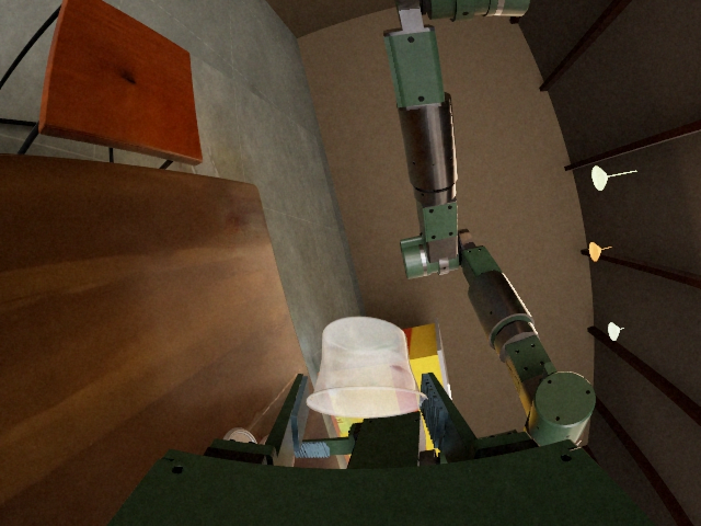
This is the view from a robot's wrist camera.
Prompt: How far do you reckon point (539,456) is from the stool located at (84,91) in m?
Response: 0.669 m.

Prompt: Guess how far the small clear cup located at (360,390) is from the lens. Answer in m.
Response: 0.207 m.

Prompt: what depth is point (267,295) at
Answer in m.
Response: 0.503 m.

Prompt: What distance is there between point (19,284) and the small clear cup located at (360,390) in m?
Response: 0.260 m.

Prompt: Depth to the stool located at (84,91), please. Answer in m.
Response: 0.349 m.

Prompt: how far past point (23,181) is point (470,269), depth-wise
Answer in m.
Response: 0.280 m.

Prompt: Which object has the greater depth, point (539,456) or point (134,373)?
Response: Point (134,373).

Prompt: Point (19,284) is how far from the camera in m?
Response: 0.141 m.

